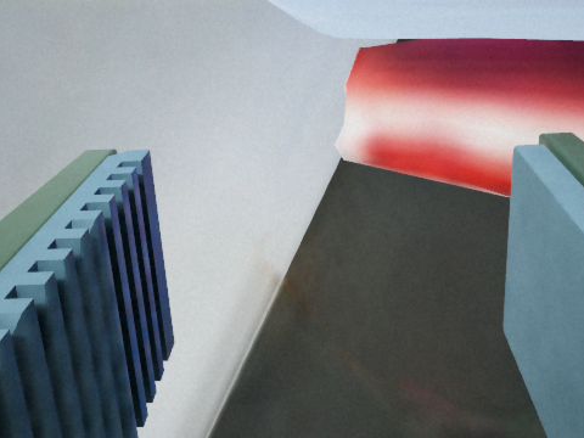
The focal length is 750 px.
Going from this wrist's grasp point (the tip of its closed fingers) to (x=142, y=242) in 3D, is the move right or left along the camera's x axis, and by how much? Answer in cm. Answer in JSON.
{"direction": "left", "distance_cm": 1.9}

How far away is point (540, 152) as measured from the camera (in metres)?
0.07

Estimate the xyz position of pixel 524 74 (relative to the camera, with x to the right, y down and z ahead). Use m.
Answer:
(0.032, -0.020, 0.102)

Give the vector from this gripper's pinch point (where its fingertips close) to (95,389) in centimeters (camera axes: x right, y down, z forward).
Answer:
(-2.0, 1.1, -2.3)

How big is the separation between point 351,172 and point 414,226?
3.7 cm

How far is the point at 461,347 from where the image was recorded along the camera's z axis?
0.20 meters

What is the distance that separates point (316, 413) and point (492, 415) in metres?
0.07

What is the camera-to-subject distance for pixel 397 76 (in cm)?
12.4

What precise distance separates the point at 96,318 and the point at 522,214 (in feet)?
0.14

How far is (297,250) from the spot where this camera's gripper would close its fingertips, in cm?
18.0

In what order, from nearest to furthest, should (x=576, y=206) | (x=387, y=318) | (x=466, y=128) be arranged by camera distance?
(x=576, y=206) → (x=466, y=128) → (x=387, y=318)

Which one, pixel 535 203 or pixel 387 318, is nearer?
pixel 535 203

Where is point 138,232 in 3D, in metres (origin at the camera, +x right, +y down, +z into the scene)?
(-0.016, 0.001, 0.076)

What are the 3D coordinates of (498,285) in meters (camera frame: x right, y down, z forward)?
(0.053, 0.017, 0.191)

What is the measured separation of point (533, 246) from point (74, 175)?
4.5cm

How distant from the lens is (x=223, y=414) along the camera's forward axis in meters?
0.29

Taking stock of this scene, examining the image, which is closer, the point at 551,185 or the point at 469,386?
the point at 551,185

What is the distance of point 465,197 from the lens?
20.5 centimetres

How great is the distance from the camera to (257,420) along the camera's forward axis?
0.876 feet

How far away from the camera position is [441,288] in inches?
8.15

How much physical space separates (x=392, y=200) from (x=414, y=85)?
10.9 centimetres

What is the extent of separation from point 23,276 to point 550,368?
0.04m

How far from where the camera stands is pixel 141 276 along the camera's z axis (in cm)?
7.8

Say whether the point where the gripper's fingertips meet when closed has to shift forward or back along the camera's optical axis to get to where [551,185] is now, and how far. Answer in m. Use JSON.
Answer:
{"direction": "back", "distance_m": 0.018}

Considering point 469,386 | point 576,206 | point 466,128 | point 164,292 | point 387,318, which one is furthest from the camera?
point 387,318

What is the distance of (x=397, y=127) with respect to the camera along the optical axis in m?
0.12

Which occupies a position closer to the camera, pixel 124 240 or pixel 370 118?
pixel 124 240
